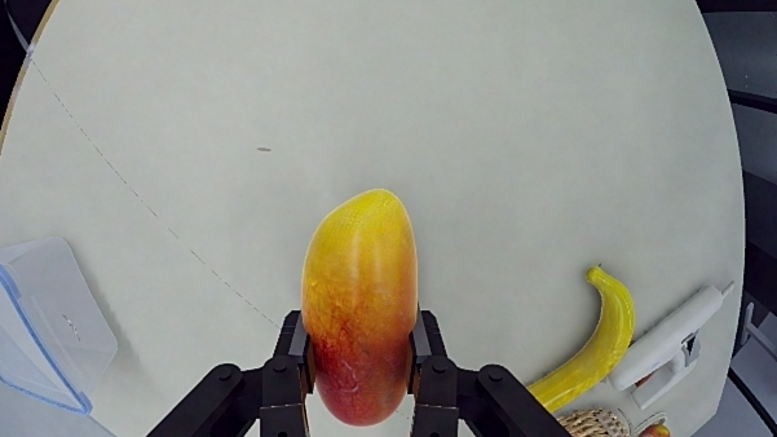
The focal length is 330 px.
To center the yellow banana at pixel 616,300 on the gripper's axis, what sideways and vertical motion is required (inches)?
7.1 inches to the right, then 1.1 inches down.
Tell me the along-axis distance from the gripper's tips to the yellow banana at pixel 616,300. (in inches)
Roughly 1.5 inches.
